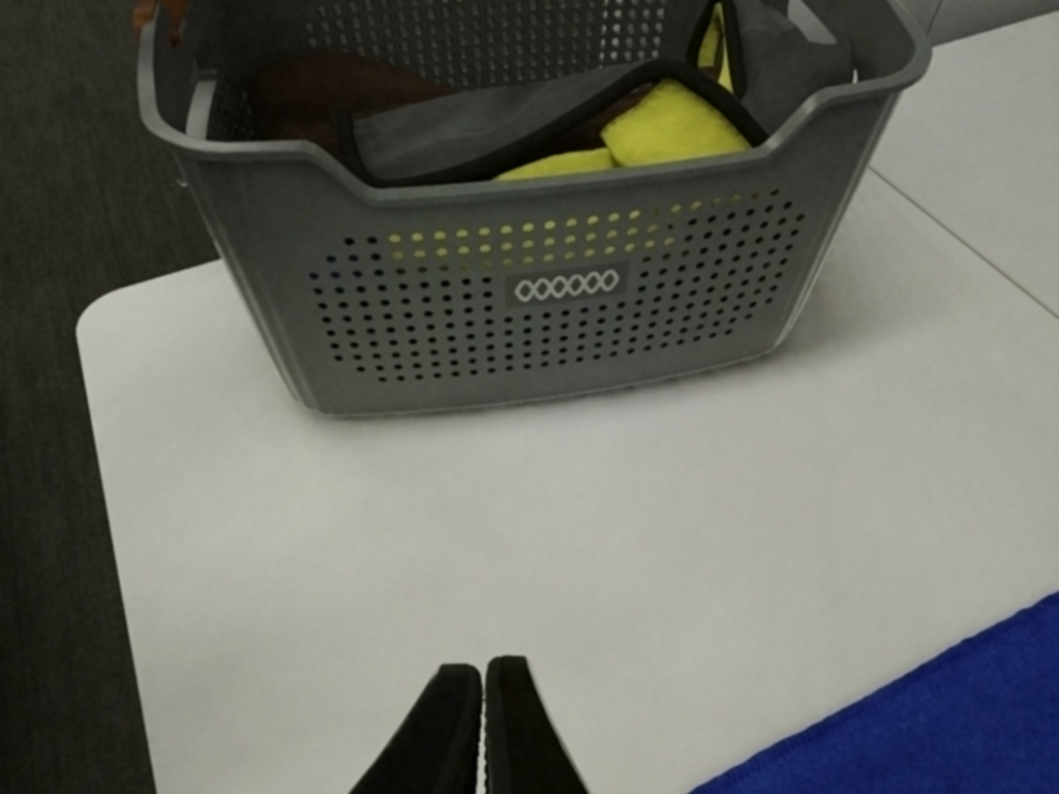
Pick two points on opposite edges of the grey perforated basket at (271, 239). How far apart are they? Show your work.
Real size ≈ 31.5 cm
Edge pixels: (197, 207), (849, 207)
Size in the image = 849 - 197 = 652 px
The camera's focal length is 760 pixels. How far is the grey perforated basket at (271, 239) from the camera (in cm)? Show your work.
Depth = focal length × real size / size in the image = 760 × 31.5 / 652 = 36.7 cm
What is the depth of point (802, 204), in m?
0.379
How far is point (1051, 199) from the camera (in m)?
0.592
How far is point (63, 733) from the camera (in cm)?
104.5
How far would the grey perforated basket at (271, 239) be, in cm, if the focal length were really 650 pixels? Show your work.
Depth = focal length × real size / size in the image = 650 × 31.5 / 652 = 31.4 cm
